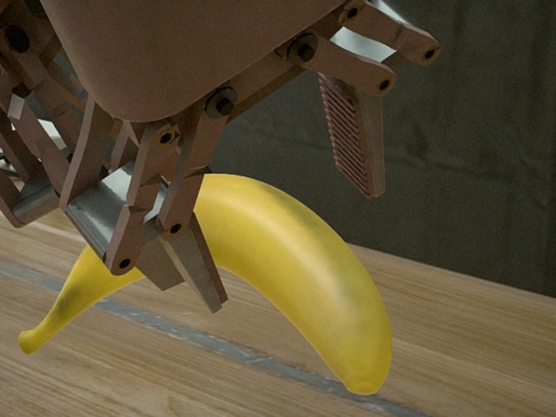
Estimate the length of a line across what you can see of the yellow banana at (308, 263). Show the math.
Real size: about 3.4 cm
Opposite edges: (272, 303), (337, 233)
Size in pixels = sqrt((337 - 272)^2 + (303 - 233)^2) = 96 px
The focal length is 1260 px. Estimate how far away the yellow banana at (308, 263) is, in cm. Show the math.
Depth = focal length * real size / size in pixels = 1260 * 3.4 / 96 = 44.6 cm
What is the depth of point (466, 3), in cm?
99.7
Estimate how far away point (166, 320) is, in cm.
83.2
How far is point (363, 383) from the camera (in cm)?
40.7
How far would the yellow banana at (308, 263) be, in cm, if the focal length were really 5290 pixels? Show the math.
Depth = focal length * real size / size in pixels = 5290 * 3.4 / 96 = 187.4 cm
